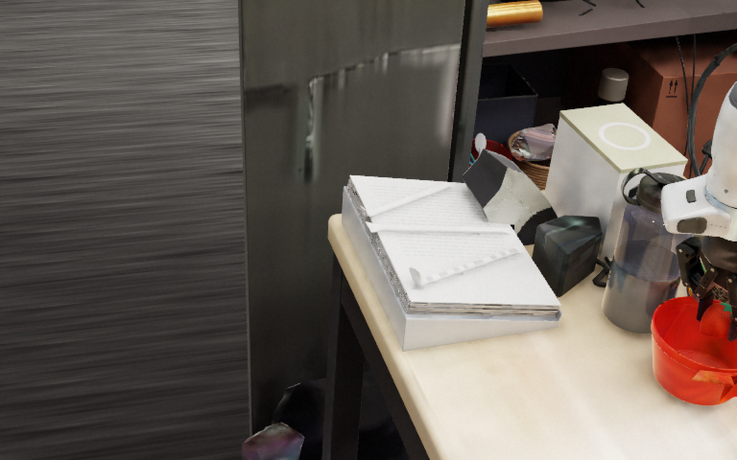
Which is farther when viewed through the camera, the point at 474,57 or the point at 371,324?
the point at 474,57

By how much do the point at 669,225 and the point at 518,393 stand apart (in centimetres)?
28.6

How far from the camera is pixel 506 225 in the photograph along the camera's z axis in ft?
5.23

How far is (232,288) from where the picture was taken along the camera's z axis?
3193 millimetres

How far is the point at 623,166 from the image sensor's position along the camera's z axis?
1530mm

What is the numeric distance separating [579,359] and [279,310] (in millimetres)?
738

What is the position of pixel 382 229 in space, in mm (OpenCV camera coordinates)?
(18, -1, 1489)

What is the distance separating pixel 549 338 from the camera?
1.46 m

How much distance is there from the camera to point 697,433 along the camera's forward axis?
1337 mm

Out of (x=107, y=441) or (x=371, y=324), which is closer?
(x=371, y=324)

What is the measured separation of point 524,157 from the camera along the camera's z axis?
208.5cm

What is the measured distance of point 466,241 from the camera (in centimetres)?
153.3

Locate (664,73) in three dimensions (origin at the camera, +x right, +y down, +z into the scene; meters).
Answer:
(0.546, -0.289, 2.076)

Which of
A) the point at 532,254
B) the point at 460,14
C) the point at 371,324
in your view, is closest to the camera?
the point at 371,324

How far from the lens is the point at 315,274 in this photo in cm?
202.1

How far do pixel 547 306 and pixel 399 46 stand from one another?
57.3 centimetres

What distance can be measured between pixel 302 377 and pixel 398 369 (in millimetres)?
767
